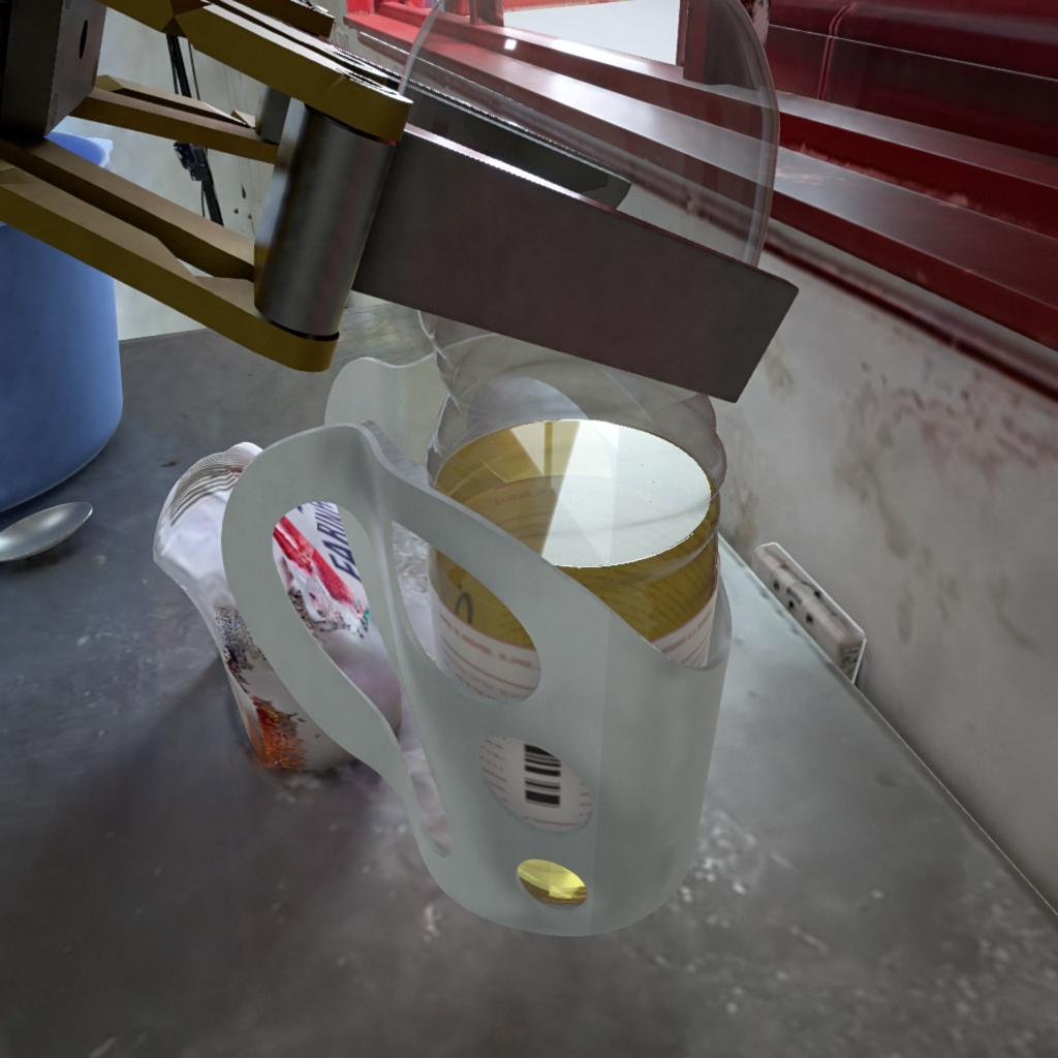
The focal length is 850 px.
(1) What's the minimum gripper opening that fits around the white wall socket at (806, 612) in cm?
Solution: 2.0 cm
(2) Measure longest side of the white wall socket at (806, 612). In cm, please.
Solution: 8.2 cm
(3) What's the distance from my viewpoint to the black tripod ring light at (198, 157) in cm?
Solution: 156.4 cm
